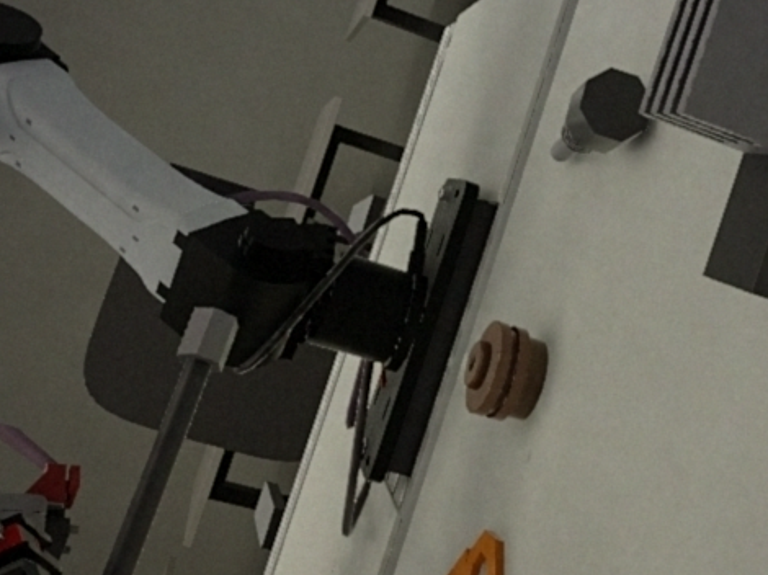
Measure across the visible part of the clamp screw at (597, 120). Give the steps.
True size: about 3.3 cm
Endpoints: (580, 85), (612, 150)
Size in the image = sqrt((612 - 580)^2 + (150 - 85)^2) = 72 px
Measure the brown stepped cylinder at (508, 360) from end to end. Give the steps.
True size: about 4.5 cm
Endpoints: (492, 419), (518, 326)
Size in the image = sqrt((518 - 492)^2 + (419 - 326)^2) = 97 px
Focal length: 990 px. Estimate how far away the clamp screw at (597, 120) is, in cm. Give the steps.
Distance = focal length * true size / size in the image = 990 * 3.3 / 72 = 45.4 cm
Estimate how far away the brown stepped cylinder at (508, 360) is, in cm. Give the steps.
Distance = focal length * true size / size in the image = 990 * 4.5 / 97 = 45.9 cm
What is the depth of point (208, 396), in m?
2.081
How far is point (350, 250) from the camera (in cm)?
60.5
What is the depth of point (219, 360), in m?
0.463
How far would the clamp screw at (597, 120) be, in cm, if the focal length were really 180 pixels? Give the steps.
Distance = focal length * true size / size in the image = 180 * 3.3 / 72 = 8.2 cm
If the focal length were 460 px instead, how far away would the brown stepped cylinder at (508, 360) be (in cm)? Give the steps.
Distance = focal length * true size / size in the image = 460 * 4.5 / 97 = 21.3 cm
